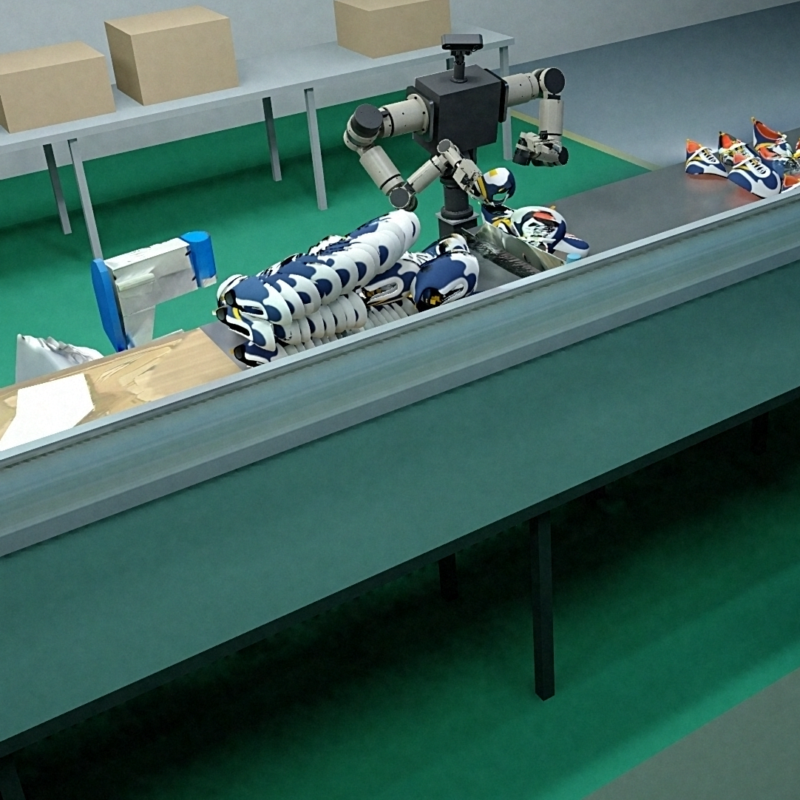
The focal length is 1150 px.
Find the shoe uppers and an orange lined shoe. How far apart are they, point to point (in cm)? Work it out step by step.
Shoe uppers: pixel (438, 287), depth ≈ 341.8 cm
Orange lined shoe: pixel (750, 168), depth ≈ 452.2 cm
Difference in the image plane ≈ 129.9 cm
Depth difference = 452.2 − 341.8 = 110.4 cm
Total distance = √(difference in the image plane² + depth difference²) = √(129.9² + 110.4²) = 170.5 cm
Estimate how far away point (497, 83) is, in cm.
441.9
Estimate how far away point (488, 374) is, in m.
3.54
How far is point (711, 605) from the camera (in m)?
3.60
